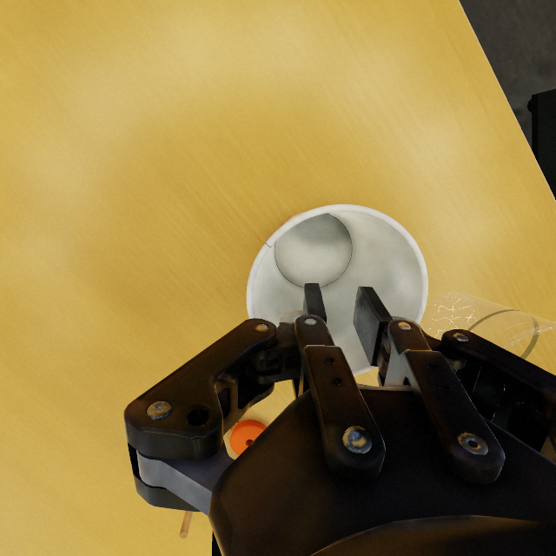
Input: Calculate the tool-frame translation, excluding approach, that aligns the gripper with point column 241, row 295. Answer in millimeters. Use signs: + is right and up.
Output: (-60, -44)
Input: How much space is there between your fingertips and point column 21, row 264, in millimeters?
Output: 252
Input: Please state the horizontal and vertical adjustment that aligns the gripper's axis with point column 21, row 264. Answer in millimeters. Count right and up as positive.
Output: (-233, -16)
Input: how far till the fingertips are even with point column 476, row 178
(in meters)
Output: 0.111
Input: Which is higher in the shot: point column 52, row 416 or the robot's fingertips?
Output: the robot's fingertips
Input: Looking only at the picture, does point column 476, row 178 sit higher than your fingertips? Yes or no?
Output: yes
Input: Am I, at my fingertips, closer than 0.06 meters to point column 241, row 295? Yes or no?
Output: no
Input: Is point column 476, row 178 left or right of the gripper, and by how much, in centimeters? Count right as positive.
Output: 11.9
